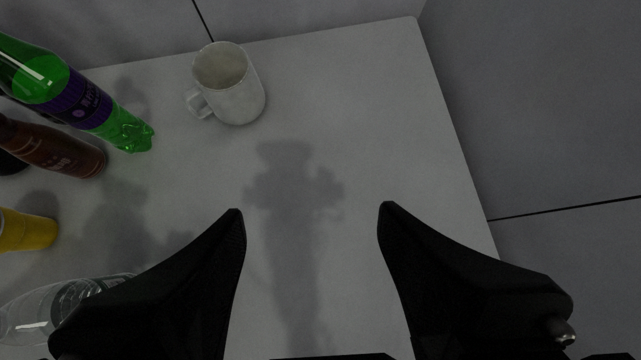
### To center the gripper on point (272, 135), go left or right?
left

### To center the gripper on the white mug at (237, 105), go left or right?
left

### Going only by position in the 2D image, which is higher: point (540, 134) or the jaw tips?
point (540, 134)

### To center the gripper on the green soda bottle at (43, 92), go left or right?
left

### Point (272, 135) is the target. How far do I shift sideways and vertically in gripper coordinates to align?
left: 57 mm and down: 44 mm

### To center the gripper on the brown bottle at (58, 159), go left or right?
left

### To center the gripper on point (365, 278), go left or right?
right

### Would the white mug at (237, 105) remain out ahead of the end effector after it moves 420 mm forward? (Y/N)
N

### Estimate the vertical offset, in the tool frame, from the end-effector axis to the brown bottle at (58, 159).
down: 50 mm

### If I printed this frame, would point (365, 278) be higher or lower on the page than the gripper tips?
lower

